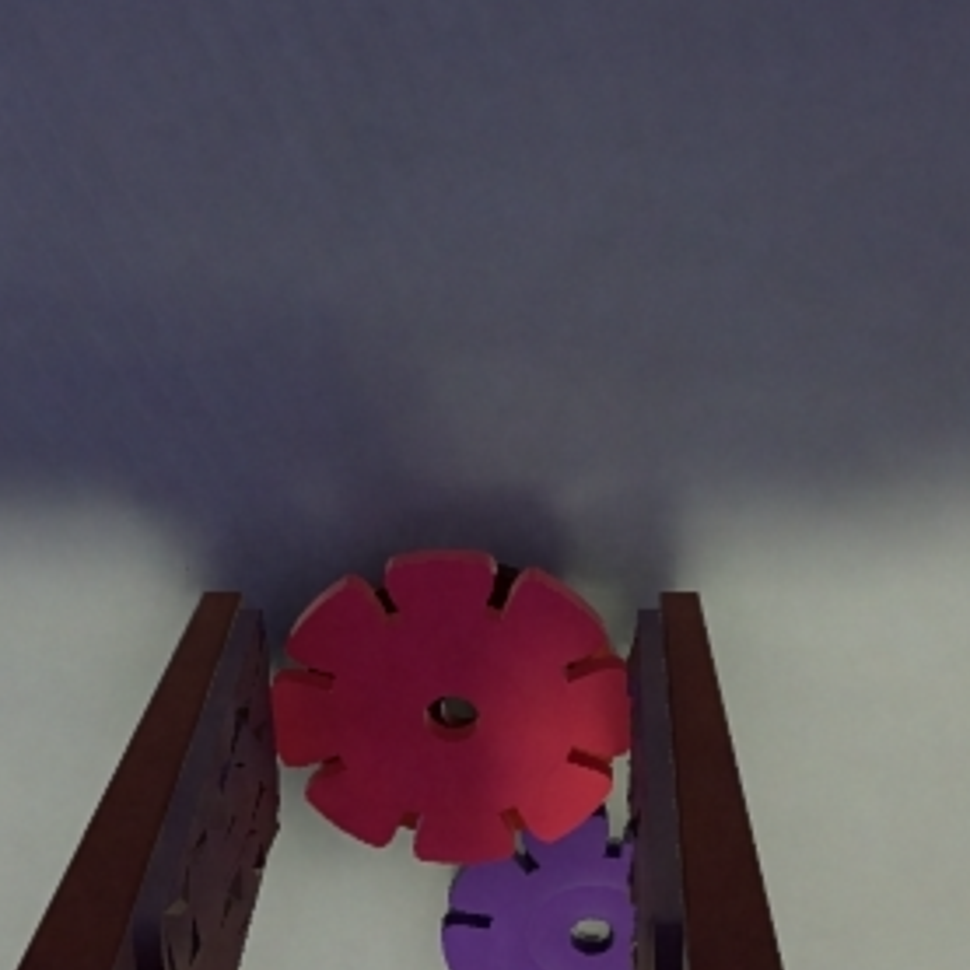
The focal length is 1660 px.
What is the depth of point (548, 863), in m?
0.177
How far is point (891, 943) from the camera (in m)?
0.184
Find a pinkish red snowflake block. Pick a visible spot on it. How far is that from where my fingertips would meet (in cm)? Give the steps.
Where the fingertips would meet: pixel (454, 707), depth: about 15.1 cm
Pinkish red snowflake block: pixel (446, 796), depth: about 15.3 cm
Ahead = object depth - fingertip depth = 15.3 - 15.1 = 0.2 cm
Right of the fingertips: about -0.1 cm
Down from the fingertips: about 0.9 cm
Total distance = sqrt(ahead^2 + right^2 + down^2) = sqrt(0.2^2 + (-0.1)^2 + 0.9^2) = 0.9 cm
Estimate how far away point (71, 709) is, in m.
0.171
